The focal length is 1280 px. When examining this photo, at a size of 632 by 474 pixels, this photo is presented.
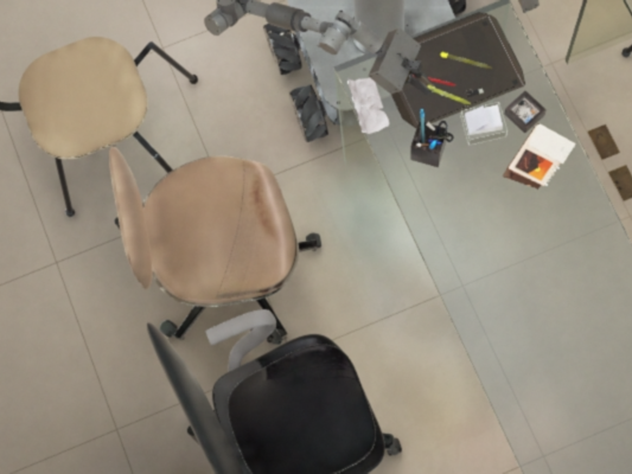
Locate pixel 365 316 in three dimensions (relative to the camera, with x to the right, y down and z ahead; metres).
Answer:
(0.161, 0.259, 4.147)

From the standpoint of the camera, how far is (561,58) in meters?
4.378

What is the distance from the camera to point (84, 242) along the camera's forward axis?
4283 millimetres

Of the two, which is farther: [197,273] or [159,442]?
[159,442]

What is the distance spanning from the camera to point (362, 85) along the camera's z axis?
357.4 cm

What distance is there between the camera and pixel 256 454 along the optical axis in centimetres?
351.3

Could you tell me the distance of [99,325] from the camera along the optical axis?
419.3 cm

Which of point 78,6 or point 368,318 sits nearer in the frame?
point 368,318

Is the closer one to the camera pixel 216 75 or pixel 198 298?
pixel 198 298

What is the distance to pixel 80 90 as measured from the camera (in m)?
3.943

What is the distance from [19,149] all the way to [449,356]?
162.1cm

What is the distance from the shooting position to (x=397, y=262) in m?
4.195

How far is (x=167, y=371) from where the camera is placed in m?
2.932

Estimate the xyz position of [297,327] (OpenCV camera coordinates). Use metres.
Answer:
(-0.061, 0.293, 4.150)

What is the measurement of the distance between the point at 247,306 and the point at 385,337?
0.463 meters

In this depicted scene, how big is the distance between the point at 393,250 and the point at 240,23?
3.246 feet

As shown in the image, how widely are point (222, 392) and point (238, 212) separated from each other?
1.705ft
